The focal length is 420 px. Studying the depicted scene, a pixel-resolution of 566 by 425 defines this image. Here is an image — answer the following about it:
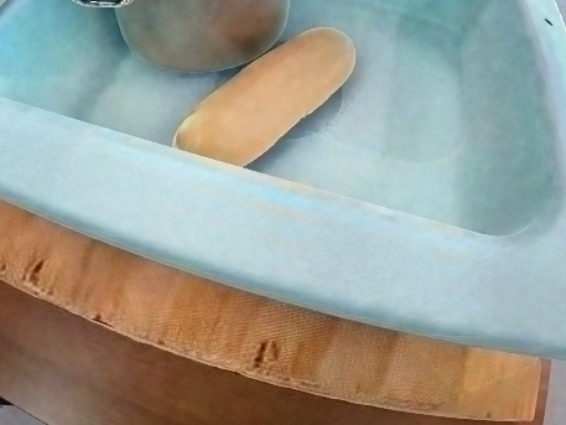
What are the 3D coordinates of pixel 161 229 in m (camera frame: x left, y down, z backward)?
(0.027, 0.004, -0.093)

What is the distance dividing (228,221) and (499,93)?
0.440ft

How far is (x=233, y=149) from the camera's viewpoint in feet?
0.484

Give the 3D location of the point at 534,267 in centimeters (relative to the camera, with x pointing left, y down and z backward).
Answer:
(-6.5, 1.6, -9.6)

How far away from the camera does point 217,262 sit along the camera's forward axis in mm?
92

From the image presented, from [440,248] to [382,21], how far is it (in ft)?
0.559

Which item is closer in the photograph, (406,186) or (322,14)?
(406,186)

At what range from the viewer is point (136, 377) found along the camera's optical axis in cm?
16.3

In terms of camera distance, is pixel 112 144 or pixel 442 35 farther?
pixel 442 35

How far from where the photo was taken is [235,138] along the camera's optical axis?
14.6 cm

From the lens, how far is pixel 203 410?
16.0cm

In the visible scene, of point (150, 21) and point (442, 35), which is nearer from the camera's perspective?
point (150, 21)

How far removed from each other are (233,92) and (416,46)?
0.120 metres

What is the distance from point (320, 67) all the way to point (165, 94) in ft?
0.238

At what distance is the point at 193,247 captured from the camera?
9.2cm

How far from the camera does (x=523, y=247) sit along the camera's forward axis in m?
0.098

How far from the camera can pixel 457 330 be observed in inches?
3.55
